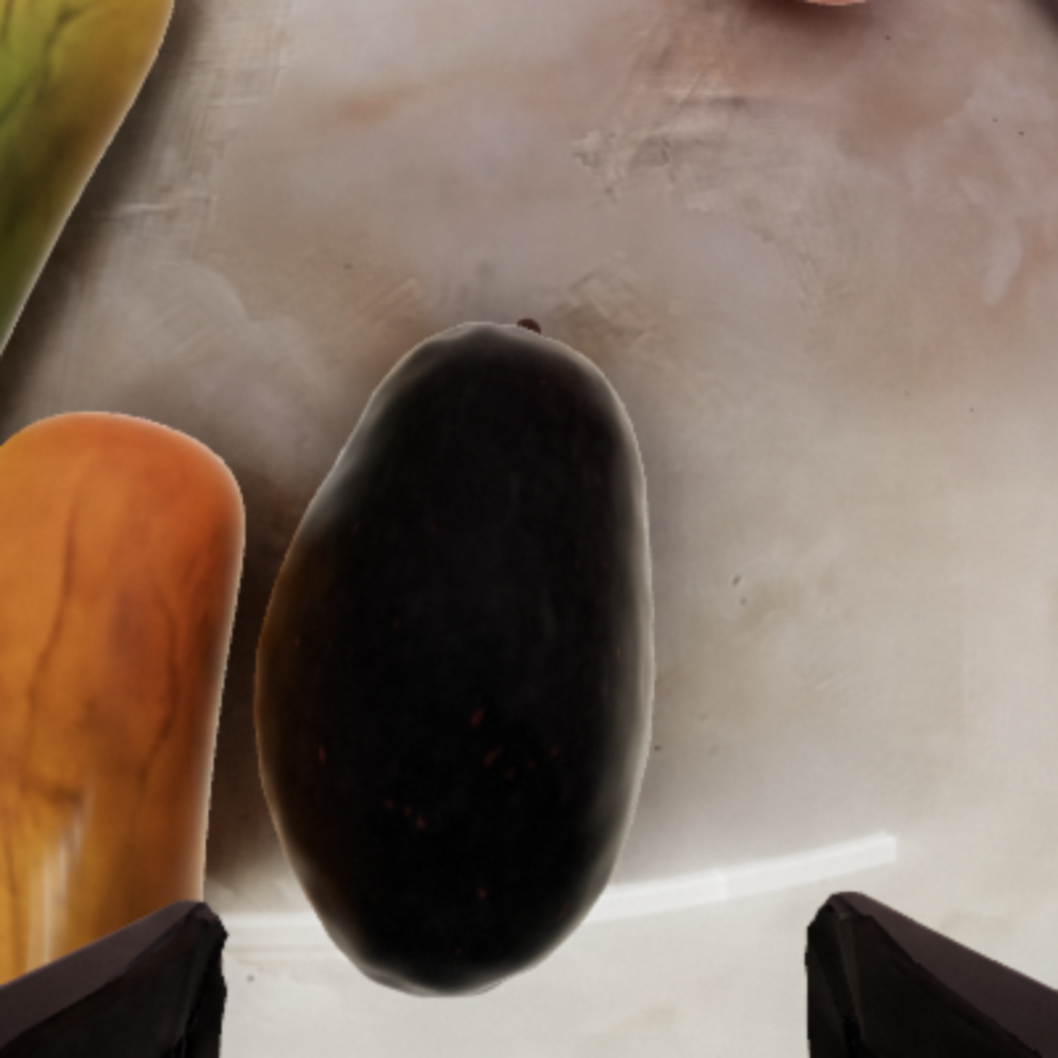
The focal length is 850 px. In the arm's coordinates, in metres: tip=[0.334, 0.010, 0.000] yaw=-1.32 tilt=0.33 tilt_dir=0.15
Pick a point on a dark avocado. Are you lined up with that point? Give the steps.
Dark avocado: pixel (513, 700)
Going straight down, the gripper lands at: (513, 926)
Gap right in the image: about 0.000 m
Gap up in the image: about 0.027 m
Image right, in the arm's axes = (cos(yaw), sin(yaw)) = (cos(-1.32), sin(-1.32)) = (0.248, -0.969)
Image up, in the arm's axes = (-sin(yaw), cos(yaw)) = (0.969, 0.248)
Move = gap right * image right + gap up * image up = 0.000 * (0.248, -0.969) + 0.027 * (0.969, 0.248) = (0.026, 0.007) m
Target = tip + move = (0.334, 0.010) + (0.026, 0.007) = (0.360, 0.017) m
Distance to move = sqrt(0.026^2 + 0.007^2) = 0.027 m
Lined up (within 0.02 m)? 0.027 >= 0.02, so no
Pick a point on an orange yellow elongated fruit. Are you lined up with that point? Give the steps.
Orange yellow elongated fruit: pixel (138, 605)
Going straight down, the gripper lands at: (513, 926)
Gap right in the image: about -0.045 m
Gap up in the image: about 0.035 m
Image right, in the arm's axes = (cos(yaw), sin(yaw)) = (cos(-1.32), sin(-1.32)) = (0.248, -0.969)
Image up, in the arm's axes = (-sin(yaw), cos(yaw)) = (0.969, 0.248)
Move = gap right * image right + gap up * image up = -0.045 * (0.248, -0.969) + 0.035 * (0.969, 0.248) = (0.023, 0.052) m
Target = tip + move = (0.334, 0.010) + (0.023, 0.052) = (0.357, 0.062) m
Distance to move = sqrt(0.023^2 + 0.052^2) = 0.057 m
Lined up (within 0.02 m)? 0.057 >= 0.02, so no
